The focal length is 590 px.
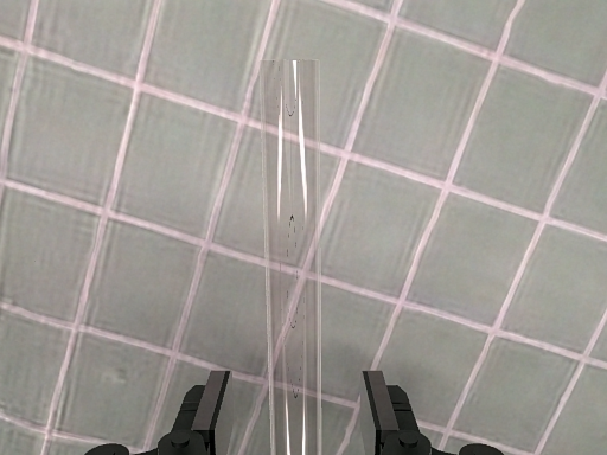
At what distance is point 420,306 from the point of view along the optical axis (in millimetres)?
229

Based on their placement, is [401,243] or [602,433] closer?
[401,243]

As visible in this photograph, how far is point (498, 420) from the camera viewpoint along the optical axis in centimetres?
24.3

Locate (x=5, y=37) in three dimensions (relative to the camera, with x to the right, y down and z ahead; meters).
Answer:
(-0.100, -0.064, 0.200)

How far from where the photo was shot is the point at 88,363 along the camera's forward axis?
0.231m

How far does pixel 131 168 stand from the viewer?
21.3 cm

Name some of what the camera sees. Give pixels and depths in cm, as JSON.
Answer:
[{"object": "clear tube", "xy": [296, 354], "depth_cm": 21.1}]

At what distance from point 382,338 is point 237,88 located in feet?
0.358

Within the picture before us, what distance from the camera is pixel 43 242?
219 mm

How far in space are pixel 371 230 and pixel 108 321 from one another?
10.6 centimetres

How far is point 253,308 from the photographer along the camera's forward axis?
0.226m

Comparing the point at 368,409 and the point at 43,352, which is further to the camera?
the point at 43,352

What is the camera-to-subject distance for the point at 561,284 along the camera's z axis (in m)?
0.227

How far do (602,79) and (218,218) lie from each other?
0.474 feet

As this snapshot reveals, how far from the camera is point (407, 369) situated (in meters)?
0.236

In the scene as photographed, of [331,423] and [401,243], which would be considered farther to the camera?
[331,423]

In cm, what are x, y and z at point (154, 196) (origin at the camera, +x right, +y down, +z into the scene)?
(-5.4, -1.1, 21.6)

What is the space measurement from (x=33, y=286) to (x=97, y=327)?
0.092 ft
